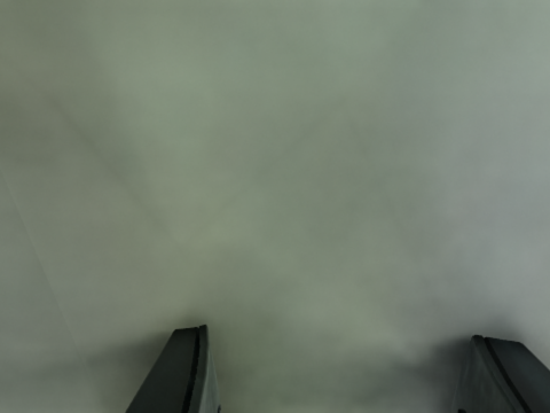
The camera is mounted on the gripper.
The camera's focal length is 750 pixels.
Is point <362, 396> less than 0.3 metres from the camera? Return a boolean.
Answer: True
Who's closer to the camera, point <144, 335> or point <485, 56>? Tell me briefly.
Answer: That would be point <485, 56>.
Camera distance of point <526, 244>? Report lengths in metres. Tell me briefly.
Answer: 0.085 metres from the camera.
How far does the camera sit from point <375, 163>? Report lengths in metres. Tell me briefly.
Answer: It's 0.081 metres away.
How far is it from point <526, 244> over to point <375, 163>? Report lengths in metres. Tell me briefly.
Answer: About 0.020 metres, straight-line.
